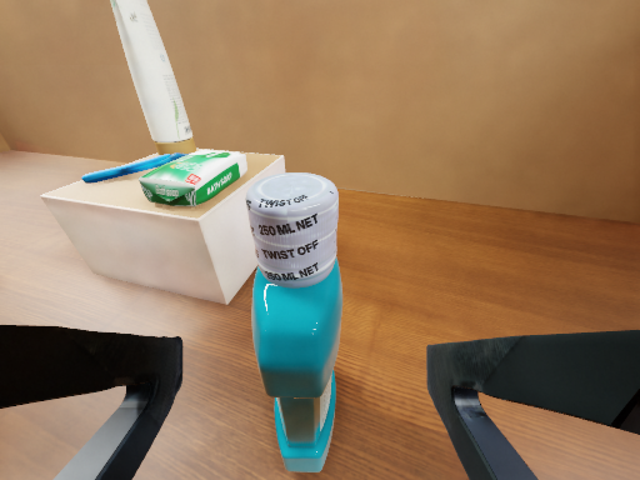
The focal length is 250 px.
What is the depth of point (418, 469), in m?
0.158
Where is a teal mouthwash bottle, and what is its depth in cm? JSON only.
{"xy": [291, 358], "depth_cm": 8.5}
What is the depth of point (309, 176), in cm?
9.5
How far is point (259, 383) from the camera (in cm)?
20.1
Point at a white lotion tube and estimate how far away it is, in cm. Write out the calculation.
Location: (165, 100)
Endpoints: (131, 75), (169, 63)
Size in pixels = √((169 - 131)² + (75 - 63)²) = 40 px
Actual size ≈ 4.3 cm
Depth = focal length · actual size / size in pixels = 250 · 4.3 / 40 = 26.9 cm
